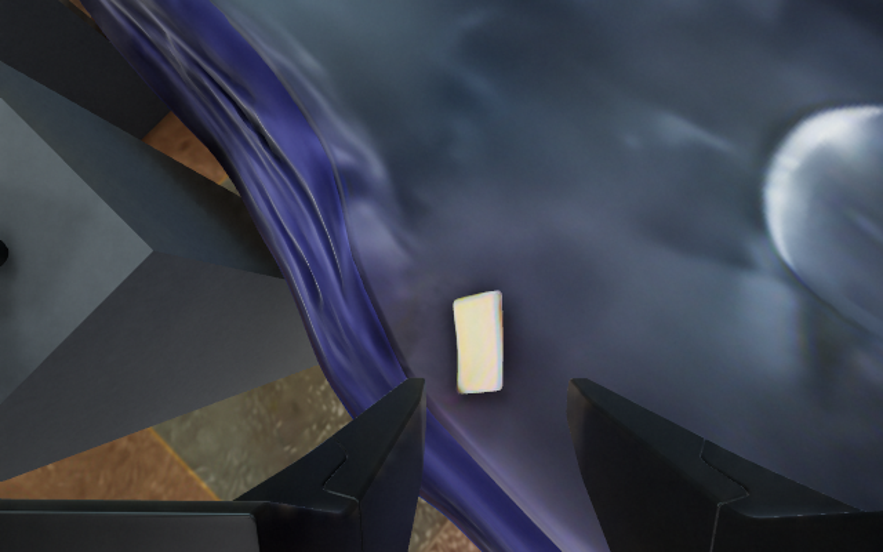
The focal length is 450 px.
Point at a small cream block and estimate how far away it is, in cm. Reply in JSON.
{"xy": [484, 358], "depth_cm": 15.0}
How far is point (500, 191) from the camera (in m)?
0.160
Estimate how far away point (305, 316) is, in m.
0.216
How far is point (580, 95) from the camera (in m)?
0.162
